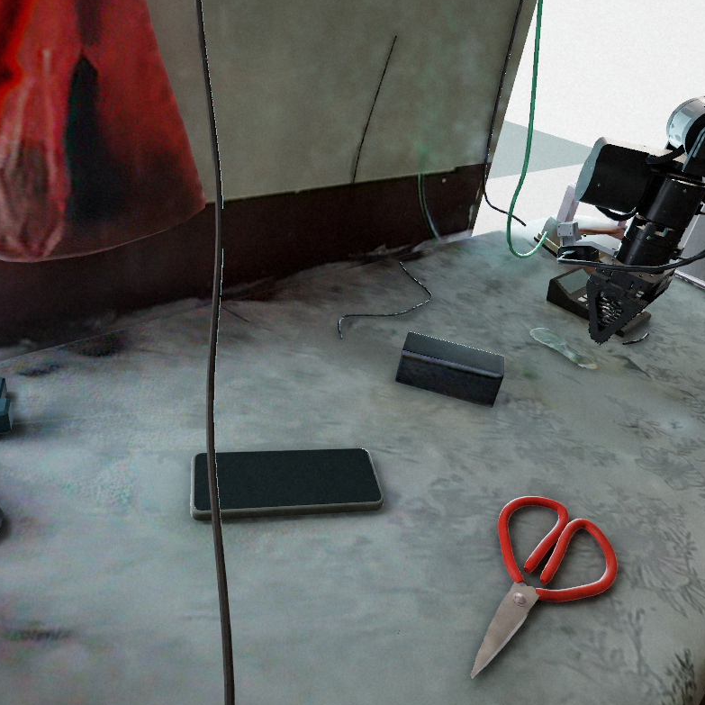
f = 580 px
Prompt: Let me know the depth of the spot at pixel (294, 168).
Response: 33.0 inches

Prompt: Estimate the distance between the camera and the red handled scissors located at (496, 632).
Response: 18.3 inches

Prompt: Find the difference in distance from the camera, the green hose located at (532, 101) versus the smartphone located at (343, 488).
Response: 10.3 inches

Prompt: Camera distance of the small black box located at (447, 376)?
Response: 28.1 inches

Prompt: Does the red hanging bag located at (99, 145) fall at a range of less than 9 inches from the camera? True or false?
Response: False

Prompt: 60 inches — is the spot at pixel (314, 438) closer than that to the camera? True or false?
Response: True

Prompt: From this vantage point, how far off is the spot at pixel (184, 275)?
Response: 31.5 inches

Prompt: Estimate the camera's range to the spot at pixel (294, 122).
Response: 31.3 inches

